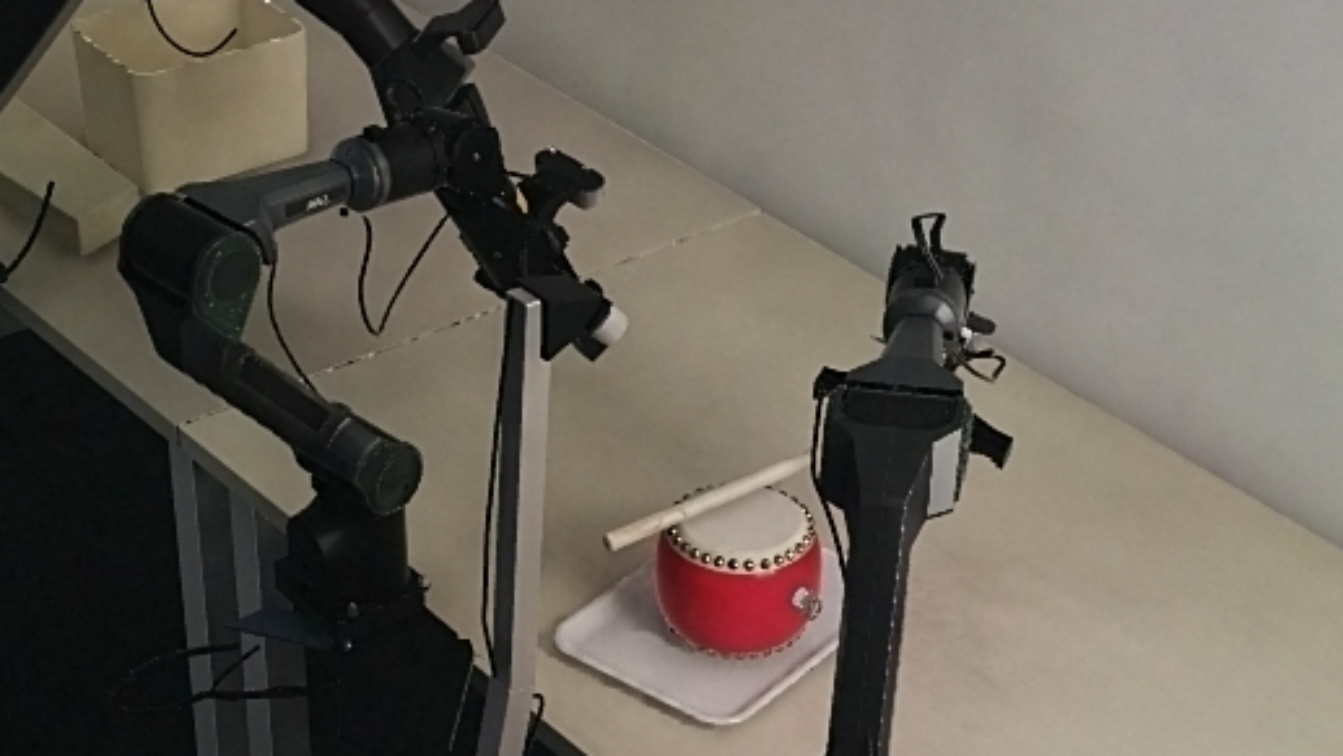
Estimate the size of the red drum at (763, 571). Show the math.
Real size ≈ 14.1 cm
Edges: (662, 615), (820, 548)
Size in the image = √((820 - 662)² + (615 - 548)²) = 172 px
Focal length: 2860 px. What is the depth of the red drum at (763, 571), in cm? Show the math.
Depth = focal length · real size / size in the image = 2860 · 14.1 / 172 = 234.5 cm
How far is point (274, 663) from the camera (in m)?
2.770
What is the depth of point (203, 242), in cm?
203.5
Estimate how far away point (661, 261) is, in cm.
293.3
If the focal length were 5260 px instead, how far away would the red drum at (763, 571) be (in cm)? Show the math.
Depth = focal length · real size / size in the image = 5260 · 14.1 / 172 = 431.2 cm
